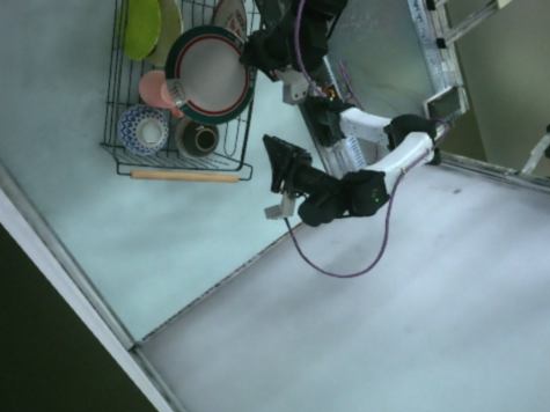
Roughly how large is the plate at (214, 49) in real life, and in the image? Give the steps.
True span ≈ 19.9 cm
Opposite edges: (210, 24), (210, 124)
Apparent span = 124 - 24 = 100 px
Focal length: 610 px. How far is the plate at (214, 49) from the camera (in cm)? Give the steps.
Depth = focal length · true span / apparent span = 610 · 19.9 / 100 = 121.4 cm
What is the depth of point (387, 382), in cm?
125.0
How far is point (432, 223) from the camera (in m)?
1.634
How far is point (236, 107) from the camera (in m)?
1.265
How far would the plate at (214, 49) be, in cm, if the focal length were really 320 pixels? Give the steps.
Depth = focal length · true span / apparent span = 320 · 19.9 / 100 = 63.7 cm
